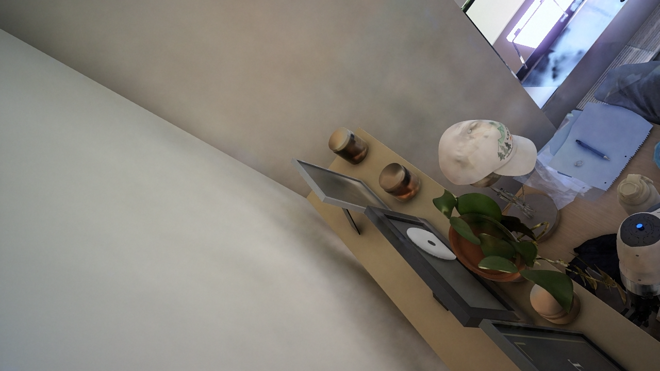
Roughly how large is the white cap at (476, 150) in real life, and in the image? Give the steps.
Real size ≈ 25.5 cm
Edge pixels: (438, 157), (532, 141)
Size in pixels = √((532 − 438)² + (157 − 141)²) = 95 px
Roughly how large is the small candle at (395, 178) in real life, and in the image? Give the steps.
Real size ≈ 9.1 cm
Edge pixels: (382, 170), (416, 193)
Size in pixels = √((416 − 382)² + (193 − 170)²) = 41 px
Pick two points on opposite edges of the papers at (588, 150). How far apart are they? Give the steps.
Real size ≈ 36.8 cm
Edge pixels: (549, 196), (624, 108)
Size in pixels = √((624 − 549)² + (196 − 108)²) = 116 px
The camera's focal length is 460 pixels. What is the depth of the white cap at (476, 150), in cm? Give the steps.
Depth = focal length × real size / size in pixels = 460 × 25.5 / 95 = 123.5 cm
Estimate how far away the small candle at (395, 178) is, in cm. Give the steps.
Depth = focal length × real size / size in pixels = 460 × 9.1 / 41 = 102.1 cm
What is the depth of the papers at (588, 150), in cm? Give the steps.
Depth = focal length × real size / size in pixels = 460 × 36.8 / 116 = 145.9 cm
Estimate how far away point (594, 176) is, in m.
1.499
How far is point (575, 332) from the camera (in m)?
0.654
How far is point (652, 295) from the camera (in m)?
0.911
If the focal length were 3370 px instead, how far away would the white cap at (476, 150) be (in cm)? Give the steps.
Depth = focal length × real size / size in pixels = 3370 × 25.5 / 95 = 904.6 cm
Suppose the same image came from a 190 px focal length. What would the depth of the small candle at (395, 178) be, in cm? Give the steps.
Depth = focal length × real size / size in pixels = 190 × 9.1 / 41 = 42.2 cm
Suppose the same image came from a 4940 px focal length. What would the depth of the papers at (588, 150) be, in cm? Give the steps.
Depth = focal length × real size / size in pixels = 4940 × 36.8 / 116 = 1567.2 cm
